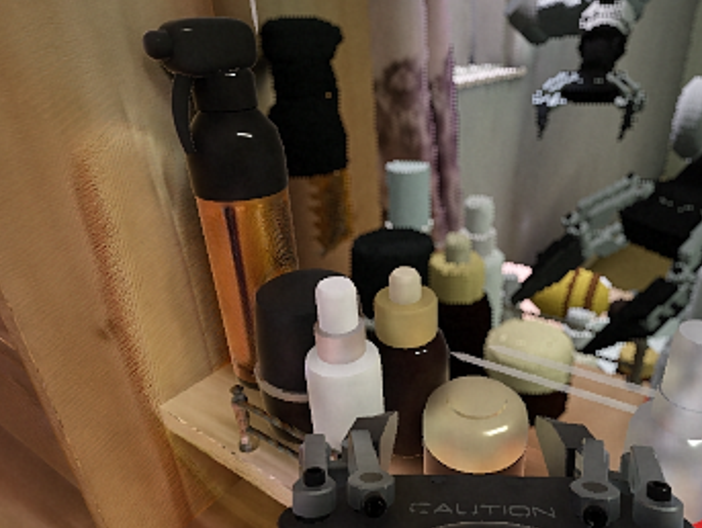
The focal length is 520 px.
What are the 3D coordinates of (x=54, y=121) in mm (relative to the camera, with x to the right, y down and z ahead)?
(-131, -63, 254)

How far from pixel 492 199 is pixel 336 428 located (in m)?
0.124

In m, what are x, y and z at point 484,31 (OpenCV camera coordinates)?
(0.053, -0.092, 0.203)

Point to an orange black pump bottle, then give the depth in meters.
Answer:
[242, 209], 0.278 meters

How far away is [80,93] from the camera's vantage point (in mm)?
259

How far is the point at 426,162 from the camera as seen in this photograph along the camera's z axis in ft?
0.796

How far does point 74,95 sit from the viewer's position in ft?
0.845

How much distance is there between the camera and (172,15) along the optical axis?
28.4 cm

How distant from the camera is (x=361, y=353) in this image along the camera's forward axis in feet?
0.734

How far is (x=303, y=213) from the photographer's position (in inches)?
12.31

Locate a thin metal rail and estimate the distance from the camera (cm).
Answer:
(238, 404), 27.1 cm

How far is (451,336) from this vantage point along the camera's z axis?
0.272 metres

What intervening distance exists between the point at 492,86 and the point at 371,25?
65 mm

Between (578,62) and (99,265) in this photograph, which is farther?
(99,265)

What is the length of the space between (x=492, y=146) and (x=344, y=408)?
130mm

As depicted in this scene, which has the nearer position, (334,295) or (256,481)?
(334,295)

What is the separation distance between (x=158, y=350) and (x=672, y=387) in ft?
0.889

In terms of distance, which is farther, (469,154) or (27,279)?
(27,279)

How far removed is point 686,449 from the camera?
0.164 metres
